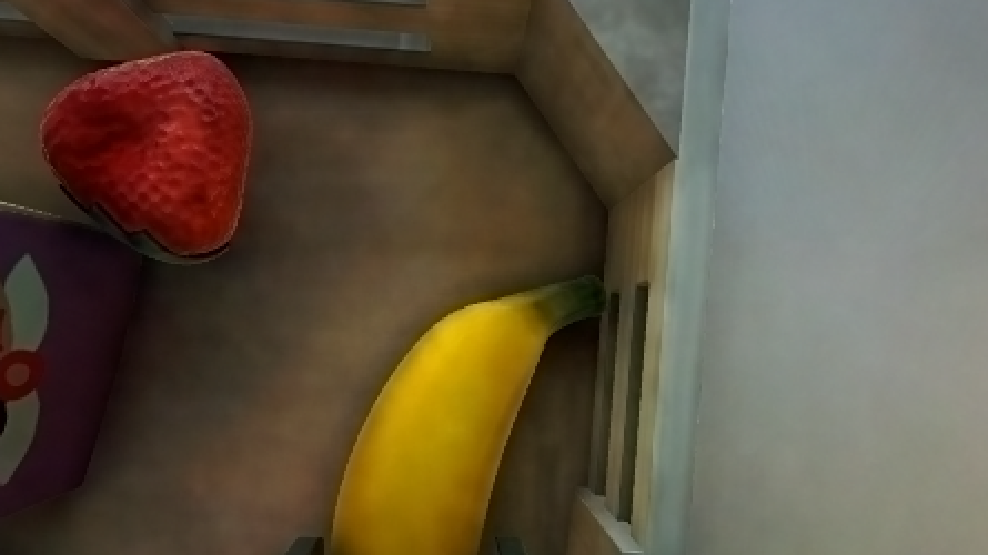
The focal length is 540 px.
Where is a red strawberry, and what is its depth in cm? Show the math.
Position in the image: (123, 152)
Edge pixels: (146, 58), (146, 254)
Apparent span = 254 − 58 = 196 px
Real span ≈ 4.3 cm
Distance from the camera = focal length × real span ÷ apparent span = 540 × 4.3 ÷ 196 = 11.8 cm
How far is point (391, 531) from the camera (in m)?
0.119
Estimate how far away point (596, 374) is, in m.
0.159
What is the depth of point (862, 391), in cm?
16.4
